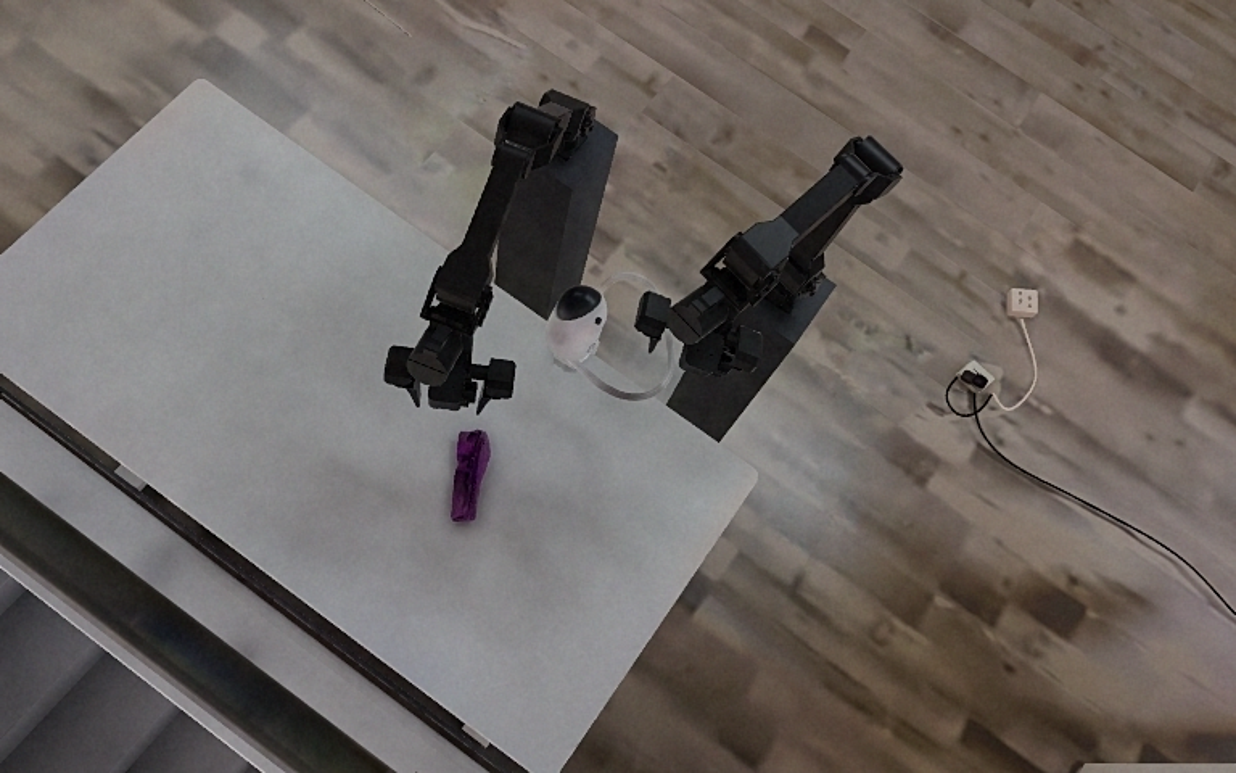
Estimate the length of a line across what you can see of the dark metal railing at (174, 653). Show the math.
True size ≈ 8.6 cm
Edge pixels: (159, 674), (199, 621)
Size in pixels = √((199 - 159)² + (674 - 621)²) = 66 px
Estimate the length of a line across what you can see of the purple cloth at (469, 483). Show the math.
True size ≈ 14.6 cm
Edge pixels: (466, 521), (475, 430)
Size in pixels = √((475 - 466)² + (521 - 430)²) = 91 px
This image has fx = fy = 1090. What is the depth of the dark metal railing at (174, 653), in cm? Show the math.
Depth = focal length · true size / size in pixels = 1090 · 8.6 / 66 = 142.0 cm
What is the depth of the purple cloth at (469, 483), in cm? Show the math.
Depth = focal length · true size / size in pixels = 1090 · 14.6 / 91 = 174.9 cm
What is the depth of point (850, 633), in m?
2.557
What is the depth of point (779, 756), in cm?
243.9
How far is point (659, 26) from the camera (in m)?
3.069
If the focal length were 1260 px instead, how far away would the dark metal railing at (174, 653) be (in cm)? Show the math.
Depth = focal length · true size / size in pixels = 1260 · 8.6 / 66 = 164.2 cm
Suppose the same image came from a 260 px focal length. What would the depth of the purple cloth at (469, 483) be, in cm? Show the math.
Depth = focal length · true size / size in pixels = 260 · 14.6 / 91 = 41.7 cm
